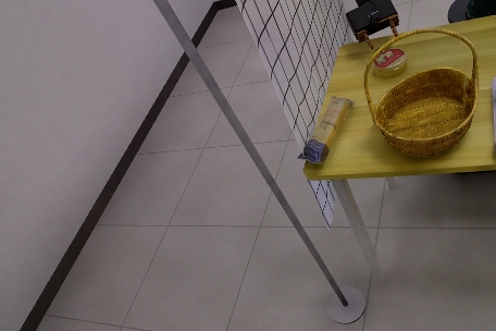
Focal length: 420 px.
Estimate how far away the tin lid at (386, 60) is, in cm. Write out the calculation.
Real span ≈ 10.0 cm
Edges: (374, 67), (404, 52)
Span in the image = √((404 − 374)² + (67 − 52)²) = 34 px
Depth = focal length × real span / span in the image = 420 × 10.0 / 34 = 123.5 cm
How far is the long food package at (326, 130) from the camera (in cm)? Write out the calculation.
Real span ≈ 6.2 cm
Edges: (317, 126), (336, 135)
Span in the image = √((336 − 317)² + (135 − 126)²) = 21 px
Depth = focal length × real span / span in the image = 420 × 6.2 / 21 = 124.0 cm
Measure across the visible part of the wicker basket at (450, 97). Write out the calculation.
Real span ≈ 29.5 cm
Edges: (422, 28), (422, 156)
Span in the image = 156 − 28 = 128 px
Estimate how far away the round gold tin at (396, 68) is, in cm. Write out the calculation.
Real span ≈ 9.0 cm
Edges: (378, 76), (407, 65)
Span in the image = √((407 − 378)² + (76 − 65)²) = 31 px
Depth = focal length × real span / span in the image = 420 × 9.0 / 31 = 121.9 cm
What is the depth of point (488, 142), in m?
1.011
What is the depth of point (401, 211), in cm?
186.9
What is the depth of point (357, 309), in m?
1.665
